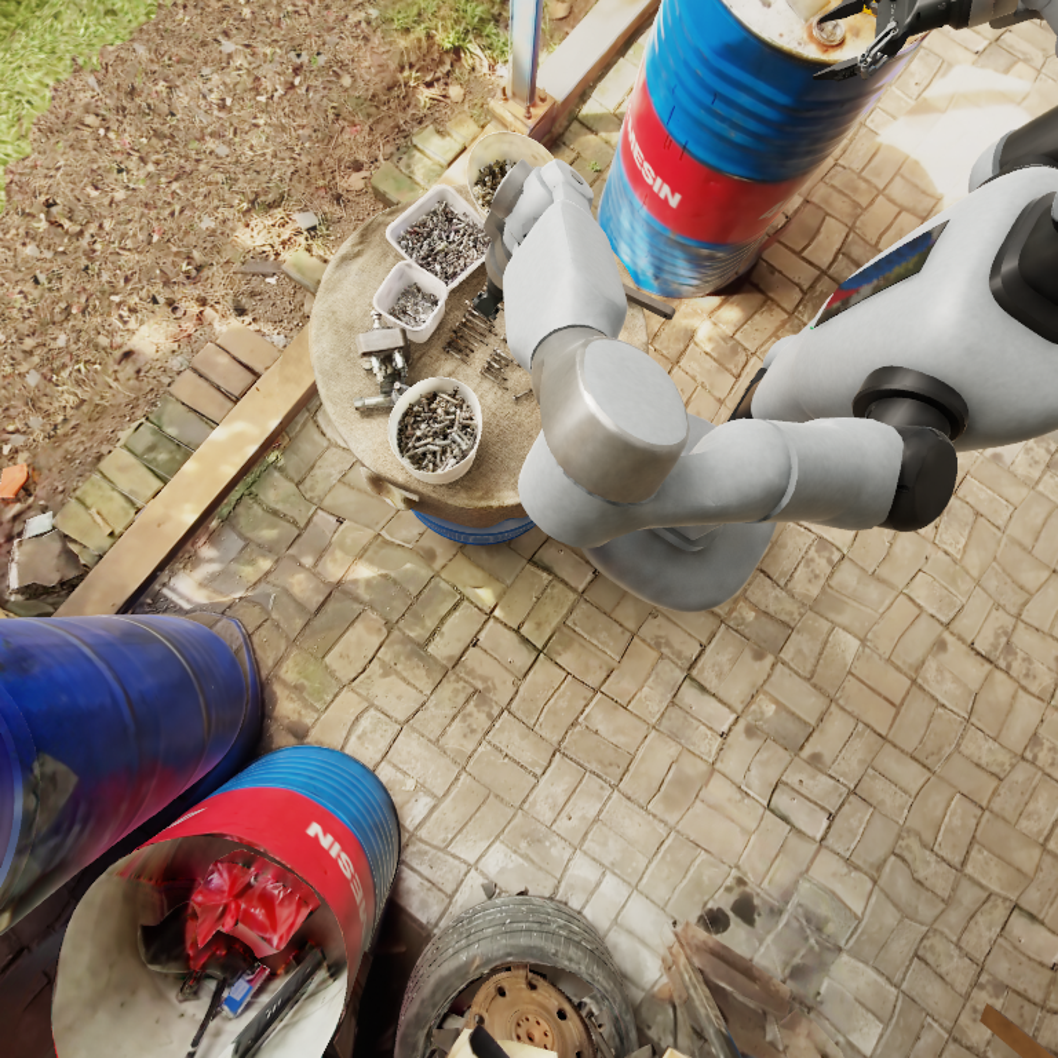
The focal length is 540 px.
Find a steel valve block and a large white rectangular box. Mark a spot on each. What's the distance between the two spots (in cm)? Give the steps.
Steel valve block: at (387, 357), depth ≈ 88.3 cm
Large white rectangular box: at (436, 196), depth ≈ 93.4 cm
Offset across the image ≈ 30.2 cm
Depth offset = 93.4 - 88.3 = 5.1 cm
Distance = √(offset across the image² + depth offset²) = √(30.2² + 5.1²) = 30.6 cm
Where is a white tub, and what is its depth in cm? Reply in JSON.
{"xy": [536, 156], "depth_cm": 91.3}
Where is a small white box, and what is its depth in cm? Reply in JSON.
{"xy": [405, 274], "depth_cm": 90.9}
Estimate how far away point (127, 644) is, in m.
1.220
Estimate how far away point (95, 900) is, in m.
1.138
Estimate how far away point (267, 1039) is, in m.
1.277
